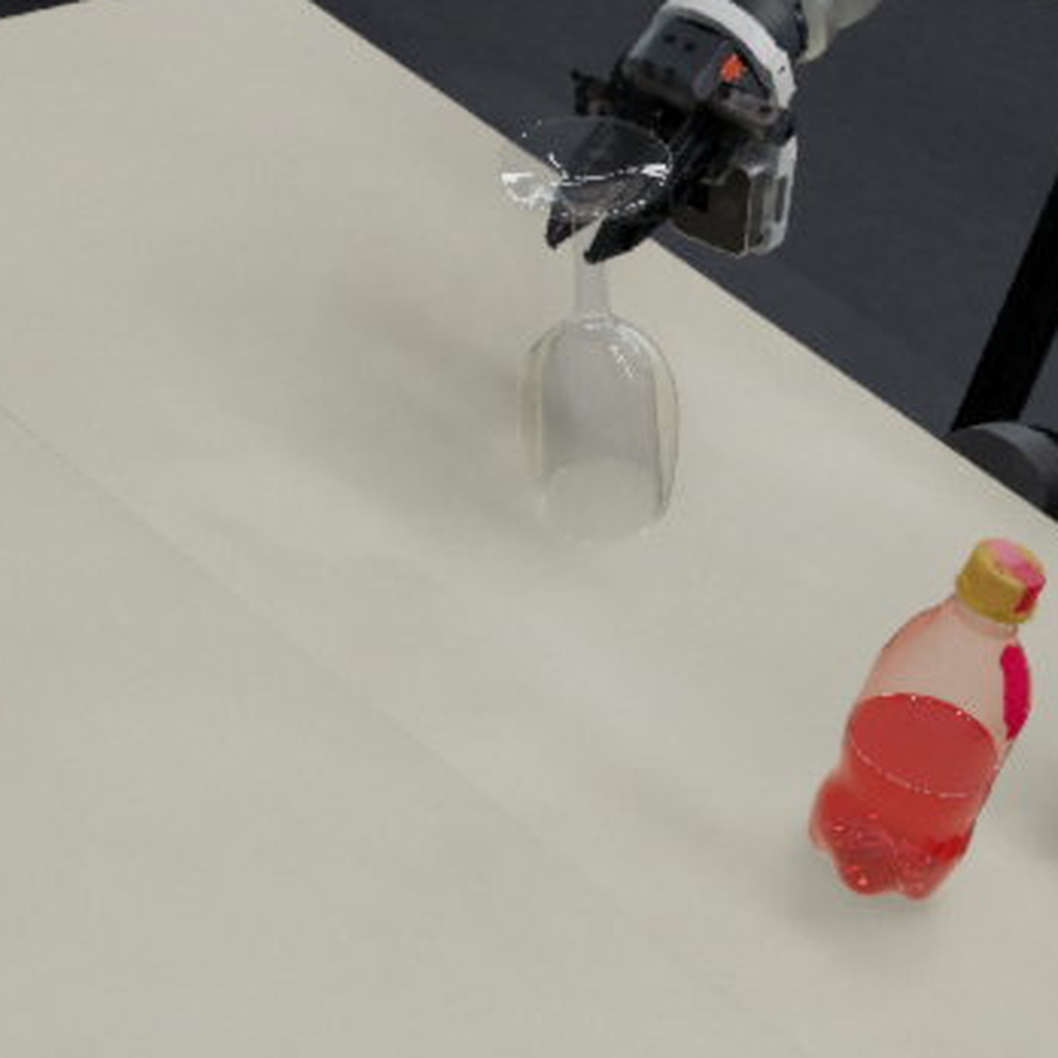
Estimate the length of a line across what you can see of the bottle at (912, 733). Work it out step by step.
Real span ≈ 6.1 cm
Edges: (851, 706), (997, 772)
Span in pixels = √((997 - 851)² + (772 - 706)²) = 160 px
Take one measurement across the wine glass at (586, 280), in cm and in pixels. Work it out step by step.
Real span ≈ 18.4 cm
Edges: (582, 115), (593, 543)
Span in pixels = √((593 - 582)² + (543 - 115)²) = 428 px
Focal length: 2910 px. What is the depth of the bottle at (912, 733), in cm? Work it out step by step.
Depth = focal length · real span / span in pixels = 2910 · 6.1 / 160 = 110.9 cm
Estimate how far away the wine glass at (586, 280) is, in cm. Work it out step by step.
Depth = focal length · real span / span in pixels = 2910 · 18.4 / 428 = 125.1 cm
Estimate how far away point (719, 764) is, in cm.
118.0
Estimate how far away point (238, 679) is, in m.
1.12
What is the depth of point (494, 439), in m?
1.30
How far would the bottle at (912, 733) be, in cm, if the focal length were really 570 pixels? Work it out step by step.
Depth = focal length · real span / span in pixels = 570 · 6.1 / 160 = 21.7 cm
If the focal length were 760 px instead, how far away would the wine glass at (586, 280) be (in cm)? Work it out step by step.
Depth = focal length · real span / span in pixels = 760 · 18.4 / 428 = 32.7 cm
